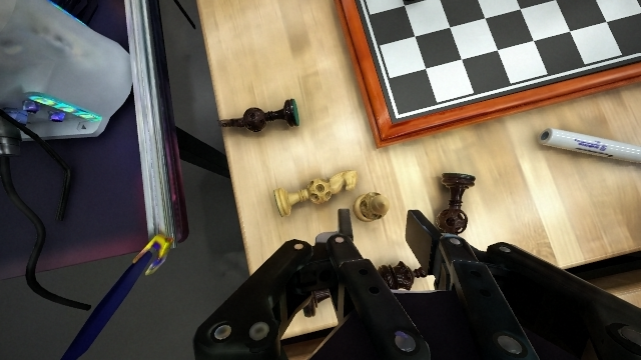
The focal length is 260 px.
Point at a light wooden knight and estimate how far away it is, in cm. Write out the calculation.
Position in the image: (324, 192)
Opposite edges: (276, 204), (357, 177)
Span in the image = sqrt((357 - 276)^2 + (204 - 177)^2) = 85 px
Actual span: about 8.7 cm
Depth = focal length * actual span / span in the image = 260 * 8.7 / 85 = 26.6 cm
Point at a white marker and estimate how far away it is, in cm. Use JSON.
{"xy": [582, 142], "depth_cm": 25.8}
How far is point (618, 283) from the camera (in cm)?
26.5
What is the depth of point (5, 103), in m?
0.32
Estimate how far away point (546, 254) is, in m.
0.26
